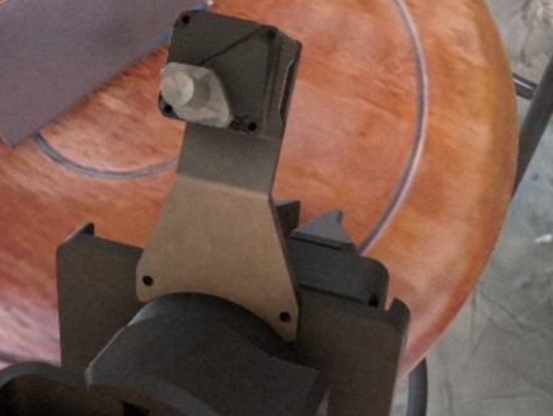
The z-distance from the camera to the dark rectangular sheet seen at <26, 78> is 37.9 cm.
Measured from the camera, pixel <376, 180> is 35.3 cm away.
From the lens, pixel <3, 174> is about 36.3 cm away.
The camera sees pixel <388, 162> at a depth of 35.6 cm.
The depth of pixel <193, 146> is 22.4 cm.
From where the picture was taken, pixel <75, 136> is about 37.3 cm away.
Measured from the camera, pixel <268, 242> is 22.4 cm away.
